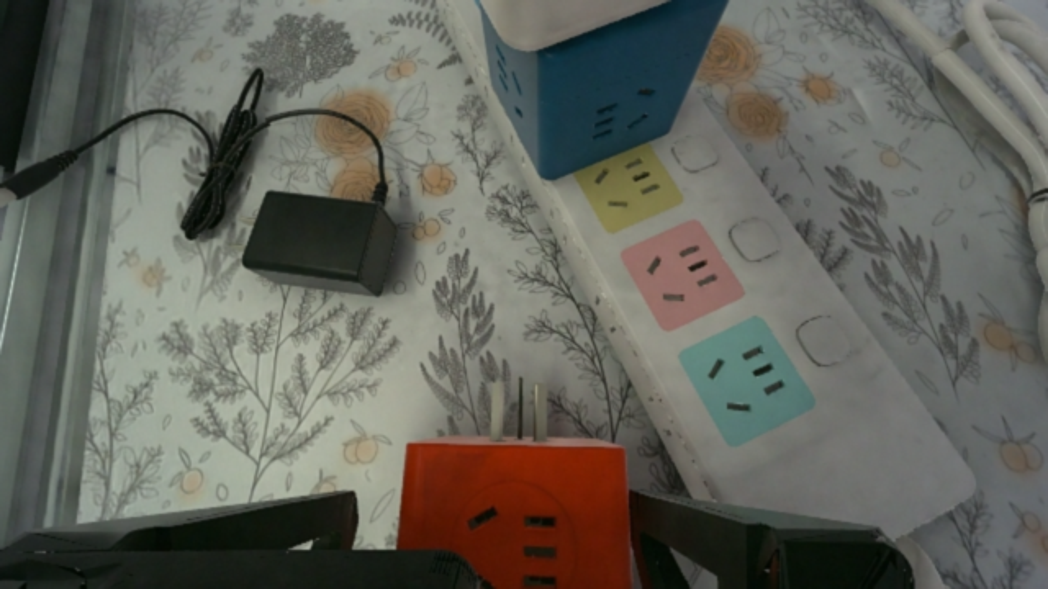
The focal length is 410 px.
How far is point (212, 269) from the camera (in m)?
0.19
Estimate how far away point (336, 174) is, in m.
0.20
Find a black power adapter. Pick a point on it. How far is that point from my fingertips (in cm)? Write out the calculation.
Where the fingertips would meet: pixel (493, 513), depth ≈ 13.2 cm
Black power adapter: pixel (280, 229), depth ≈ 16.5 cm
Ahead = object depth − fingertip depth = 16.5 − 13.2 = 3.3 cm
Right of the fingertips ≈ -8.8 cm
Down from the fingertips ≈ -9.6 cm
Total distance = √(ahead² + right² + down²) = √(3.3² + (-8.8)² + (-9.6)²) = 13.4 cm
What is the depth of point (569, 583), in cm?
9.7
